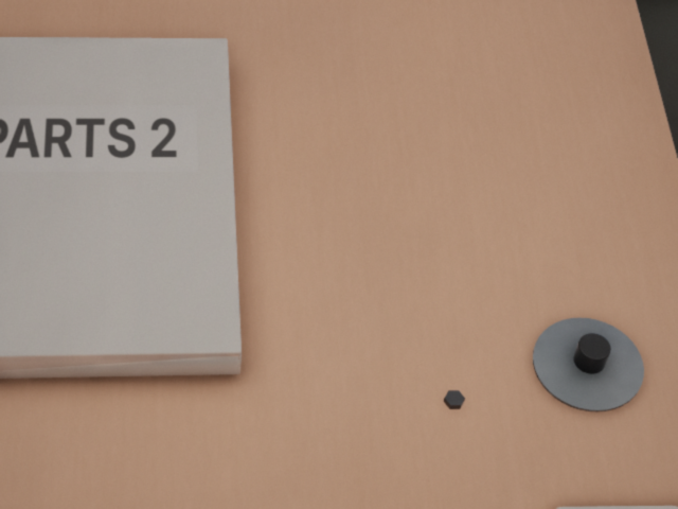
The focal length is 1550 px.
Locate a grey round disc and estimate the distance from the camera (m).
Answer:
(599, 372), 1.043 m

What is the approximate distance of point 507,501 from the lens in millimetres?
982

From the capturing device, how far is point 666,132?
119.7 centimetres

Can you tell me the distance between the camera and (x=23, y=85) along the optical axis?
1133 mm

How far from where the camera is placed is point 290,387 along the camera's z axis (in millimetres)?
1021

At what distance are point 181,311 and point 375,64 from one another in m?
0.303

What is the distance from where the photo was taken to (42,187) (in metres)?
1.073

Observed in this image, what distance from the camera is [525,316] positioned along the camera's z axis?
1.074 m

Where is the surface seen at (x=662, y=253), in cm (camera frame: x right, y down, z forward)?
(23.4, 0.0, 112.0)

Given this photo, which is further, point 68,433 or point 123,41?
point 123,41

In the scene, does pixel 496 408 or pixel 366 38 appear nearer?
pixel 496 408

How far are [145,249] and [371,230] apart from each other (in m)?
0.167

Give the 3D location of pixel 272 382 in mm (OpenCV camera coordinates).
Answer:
(-44, 84, 1022)

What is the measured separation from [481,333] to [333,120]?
0.714 ft

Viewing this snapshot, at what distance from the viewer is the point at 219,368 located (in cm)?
101.2

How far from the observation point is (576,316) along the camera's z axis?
1.078 m

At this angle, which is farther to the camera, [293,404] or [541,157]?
[541,157]

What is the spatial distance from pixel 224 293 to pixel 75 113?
0.632 feet
